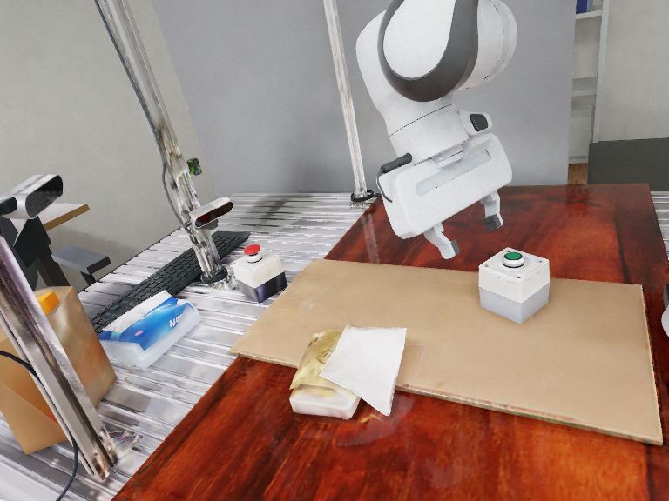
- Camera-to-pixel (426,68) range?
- 16.0 inches
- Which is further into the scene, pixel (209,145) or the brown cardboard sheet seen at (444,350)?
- pixel (209,145)
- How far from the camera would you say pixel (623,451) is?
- 18.1 inches
